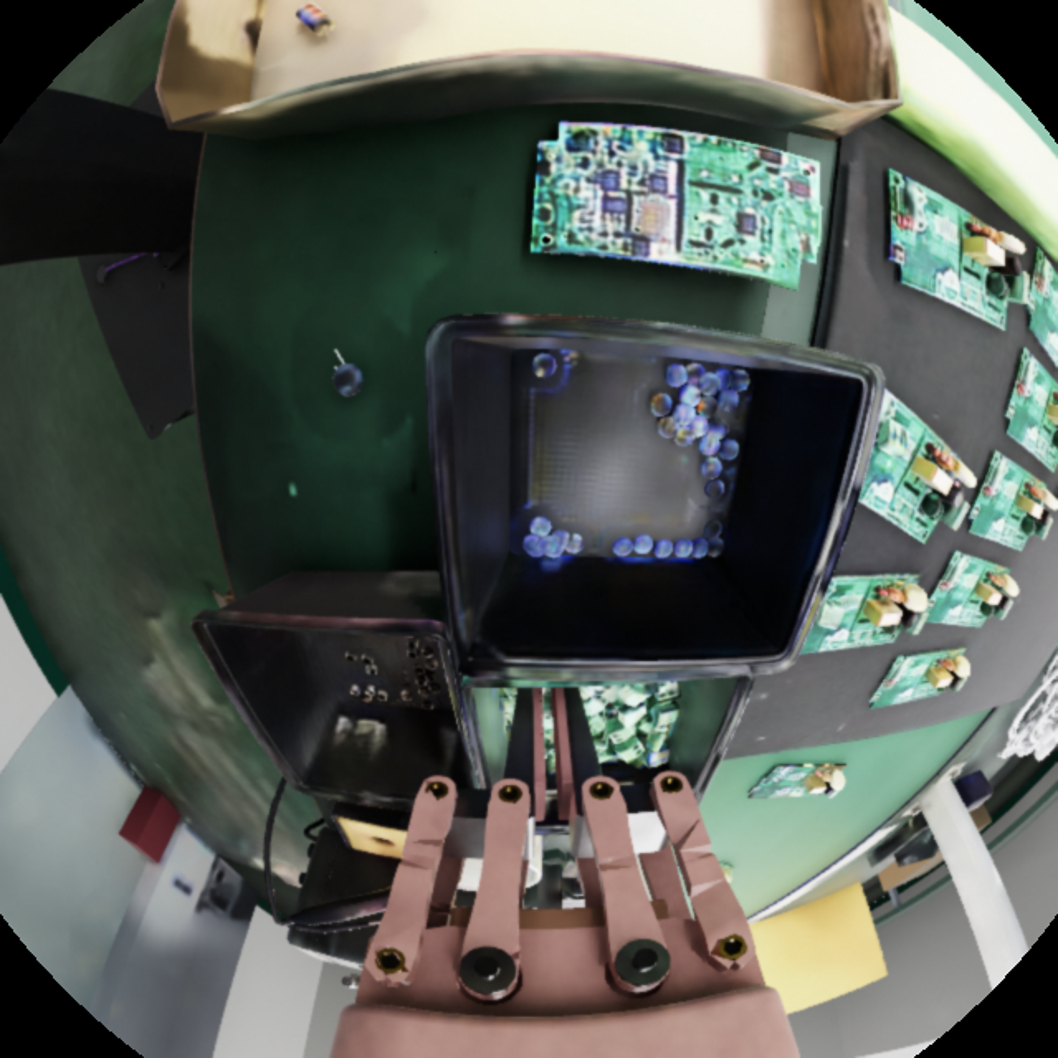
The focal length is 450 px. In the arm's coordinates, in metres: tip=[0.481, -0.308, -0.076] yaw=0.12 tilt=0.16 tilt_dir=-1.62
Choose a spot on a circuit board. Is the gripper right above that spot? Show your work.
Circuit board: at (1005, 486)
Going straight down, the gripper lands at: (546, 657)
Offset right in the image ≈ 0.249 m
Offset up in the image ≈ 0.081 m
Image right, in the arm's axes = (cos(yaw), sin(yaw)) = (cos(0.12), sin(0.12)) = (0.993, 0.120)
Image up, in the arm's axes = (-sin(yaw), cos(yaw)) = (-0.120, 0.993)
Move = offset right · image right + offset up · image up = 0.249 · (0.993, 0.120) + 0.081 · (-0.120, 0.993) = (0.238, 0.110) m
Goal = tip + move = (0.481, -0.308) + (0.238, 0.110) = (0.719, -0.198) m
Distance to move = √(0.238² + 0.110²) = 0.262 m
Lined up (within 0.02 m)? 0.262 ≥ 0.02, so no
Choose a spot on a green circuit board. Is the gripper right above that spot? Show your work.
Green circuit board: at (799, 782)
Going straight down, the gripper lands at: (546, 657)
Offset right in the image ≈ 0.204 m
Offset up in the image ≈ -0.174 m
Image right, in the arm's axes = (cos(yaw), sin(yaw)) = (cos(0.12), sin(0.12)) = (0.993, 0.120)
Image up, in the arm's axes = (-sin(yaw), cos(yaw)) = (-0.120, 0.993)
Move = offset right · image right + offset up · image up = 0.204 · (0.993, 0.120) + (-0.174) · (-0.120, 0.993) = (0.223, -0.148) m
Goal = tip + move = (0.481, -0.308) + (0.223, -0.148) = (0.704, -0.456) m
Distance to move = √(0.223² + (-0.148)²) = 0.268 m
Lined up (within 0.02 m)? 0.268 ≥ 0.02, so no
